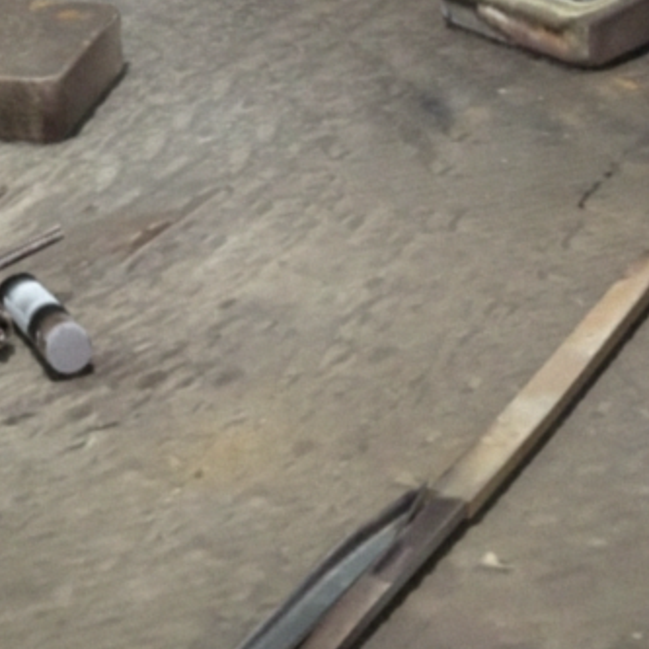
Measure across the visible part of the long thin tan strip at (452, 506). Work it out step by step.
Actual size ~ 1.1 cm
Opposite edges: (430, 486), (468, 520)
Apparent size = sqrt((468 - 430)**2 + (520 - 486)**2) = 51 px
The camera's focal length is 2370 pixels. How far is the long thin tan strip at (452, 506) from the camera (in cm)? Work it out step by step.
Distance from the camera = focal length * actual size / apparent size = 2370 * 1.1 / 51 = 51.1 cm
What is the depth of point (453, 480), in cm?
51.0
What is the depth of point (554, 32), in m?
0.706
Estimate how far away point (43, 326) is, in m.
0.567
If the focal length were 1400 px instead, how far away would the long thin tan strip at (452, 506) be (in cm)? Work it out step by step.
Distance from the camera = focal length * actual size / apparent size = 1400 * 1.1 / 51 = 30.2 cm
